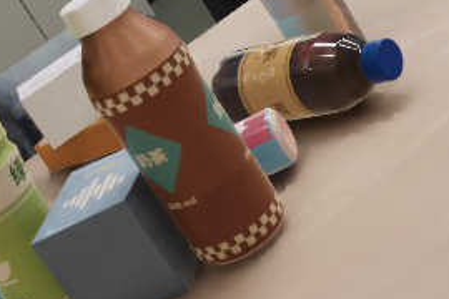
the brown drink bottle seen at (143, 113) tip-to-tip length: 6in
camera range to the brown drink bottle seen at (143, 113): 24in
